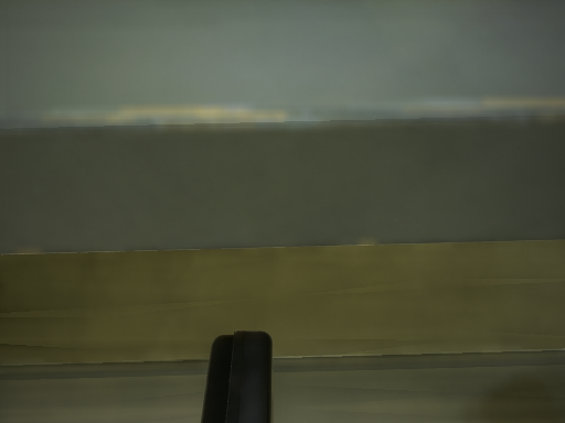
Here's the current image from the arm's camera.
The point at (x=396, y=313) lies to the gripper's right.
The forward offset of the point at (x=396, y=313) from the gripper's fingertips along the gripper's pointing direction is 79 mm.
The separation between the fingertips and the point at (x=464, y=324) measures 129 mm.
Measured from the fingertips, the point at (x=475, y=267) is 143 mm away.
